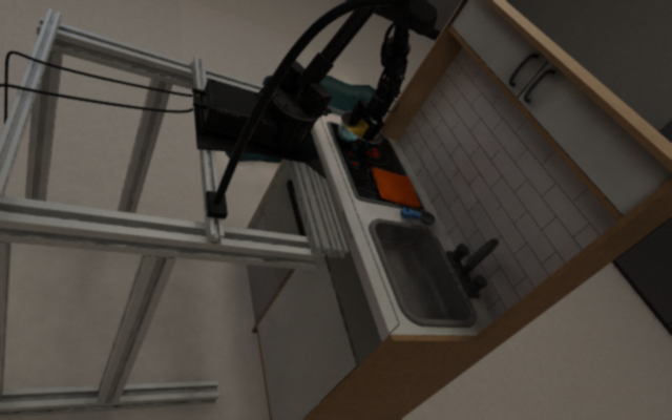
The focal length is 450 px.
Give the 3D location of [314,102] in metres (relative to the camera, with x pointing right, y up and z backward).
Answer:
(-0.037, 0.183, -0.763)

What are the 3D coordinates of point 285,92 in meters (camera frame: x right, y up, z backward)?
(-0.091, 0.209, -0.799)

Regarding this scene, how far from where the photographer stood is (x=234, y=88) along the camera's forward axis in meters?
0.796

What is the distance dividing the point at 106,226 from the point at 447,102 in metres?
0.809

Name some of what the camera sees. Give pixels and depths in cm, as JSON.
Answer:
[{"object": "orange cloth", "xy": [396, 190], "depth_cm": 102.2}, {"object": "blue-handled scoop", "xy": [431, 221], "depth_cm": 100.4}]

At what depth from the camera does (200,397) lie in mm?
1002

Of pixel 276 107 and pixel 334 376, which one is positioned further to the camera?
pixel 334 376

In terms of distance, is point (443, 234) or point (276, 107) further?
point (443, 234)

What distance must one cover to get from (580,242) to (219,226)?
58.4 centimetres

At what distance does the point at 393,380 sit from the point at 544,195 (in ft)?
1.455

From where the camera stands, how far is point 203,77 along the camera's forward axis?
2.925 feet

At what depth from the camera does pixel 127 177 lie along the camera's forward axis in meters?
1.075

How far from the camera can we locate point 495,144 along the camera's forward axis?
937mm

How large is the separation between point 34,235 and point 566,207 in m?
0.805

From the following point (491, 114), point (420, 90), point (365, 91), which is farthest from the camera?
point (365, 91)

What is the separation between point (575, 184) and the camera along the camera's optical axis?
770mm

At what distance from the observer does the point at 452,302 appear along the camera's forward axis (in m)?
0.898

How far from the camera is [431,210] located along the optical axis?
1055mm
